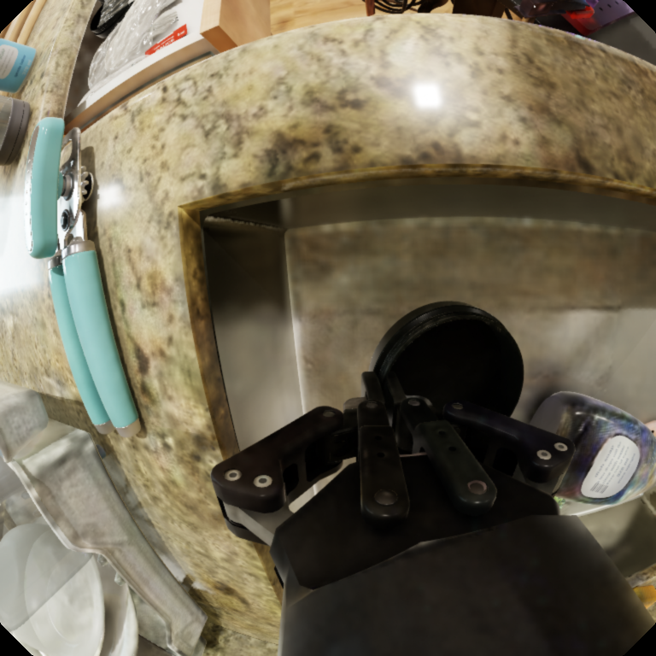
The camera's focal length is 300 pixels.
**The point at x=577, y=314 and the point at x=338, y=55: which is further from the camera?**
the point at x=577, y=314

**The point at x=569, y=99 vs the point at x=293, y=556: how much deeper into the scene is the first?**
roughly 2.2cm

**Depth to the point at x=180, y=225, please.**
roughly 13.5cm

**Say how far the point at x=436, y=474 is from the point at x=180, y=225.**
roughly 15.4cm

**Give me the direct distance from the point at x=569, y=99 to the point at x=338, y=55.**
roughly 10.9cm

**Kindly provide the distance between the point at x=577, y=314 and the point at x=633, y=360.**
roughly 11.4cm

